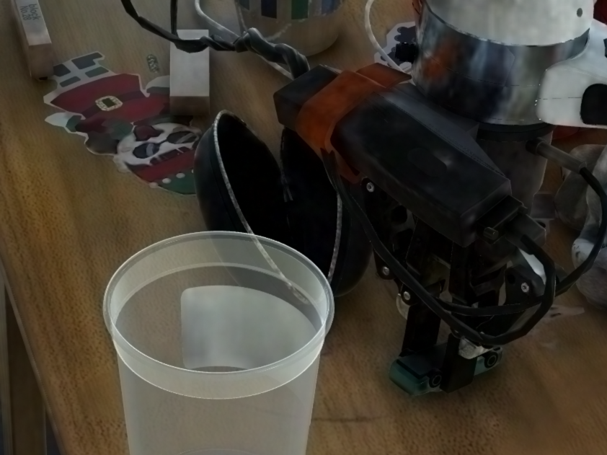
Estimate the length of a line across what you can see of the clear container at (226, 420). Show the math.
Physical size ≈ 9.7 cm
Opposite edges: (122, 392), (315, 392)
Size in the image = 315 - 122 = 193 px
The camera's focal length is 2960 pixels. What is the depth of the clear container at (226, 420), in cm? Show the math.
Distance = focal length · physical size / size in the image = 2960 · 9.7 / 193 = 148.8 cm
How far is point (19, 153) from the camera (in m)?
1.808
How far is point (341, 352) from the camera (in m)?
1.669
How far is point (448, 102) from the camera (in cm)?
151.5
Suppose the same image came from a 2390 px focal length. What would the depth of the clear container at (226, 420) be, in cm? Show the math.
Distance = focal length · physical size / size in the image = 2390 · 9.7 / 193 = 120.1 cm
